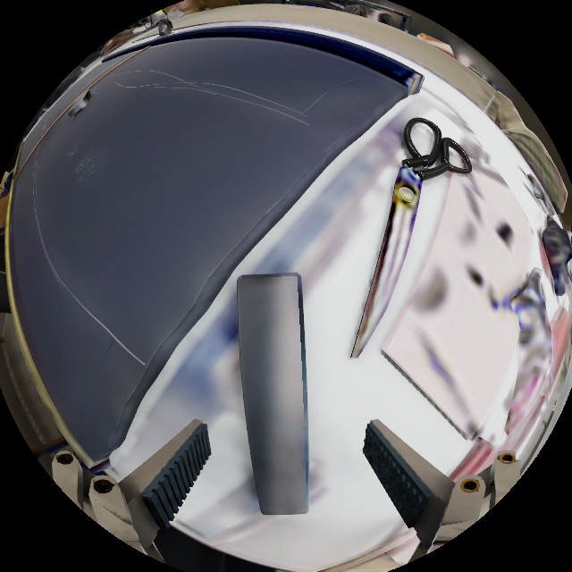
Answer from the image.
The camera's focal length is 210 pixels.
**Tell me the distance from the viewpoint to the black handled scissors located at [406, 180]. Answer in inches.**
6.4in

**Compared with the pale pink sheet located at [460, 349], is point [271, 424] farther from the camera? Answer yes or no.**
No

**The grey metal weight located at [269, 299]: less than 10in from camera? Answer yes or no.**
Yes

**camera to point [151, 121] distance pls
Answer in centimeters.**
16.7cm

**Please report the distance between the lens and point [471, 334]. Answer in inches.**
5.6in

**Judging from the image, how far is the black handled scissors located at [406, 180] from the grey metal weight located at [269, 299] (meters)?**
0.173m

